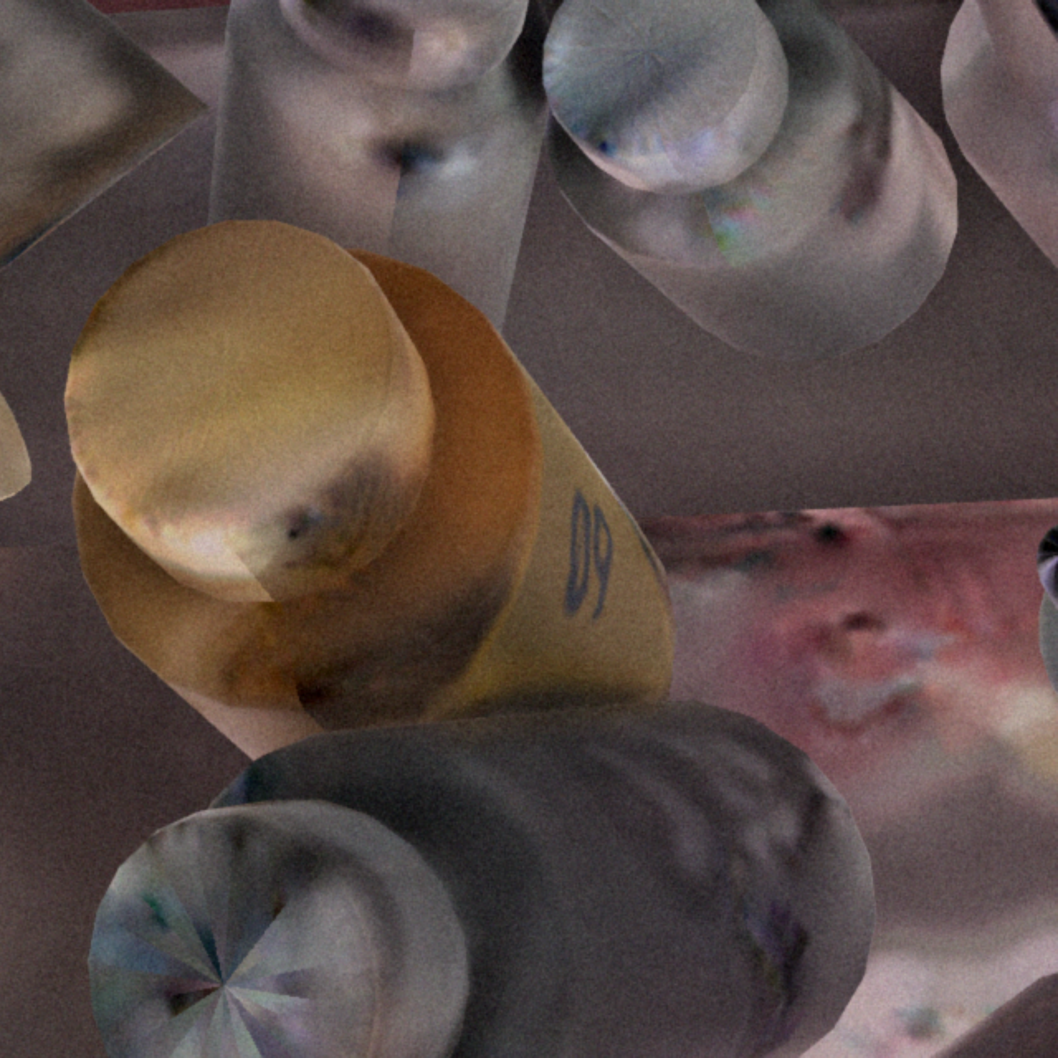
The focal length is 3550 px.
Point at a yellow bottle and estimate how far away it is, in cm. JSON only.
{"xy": [220, 405], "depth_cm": 29.1}
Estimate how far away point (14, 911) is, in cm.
39.5
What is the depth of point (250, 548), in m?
0.29
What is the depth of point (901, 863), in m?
0.39
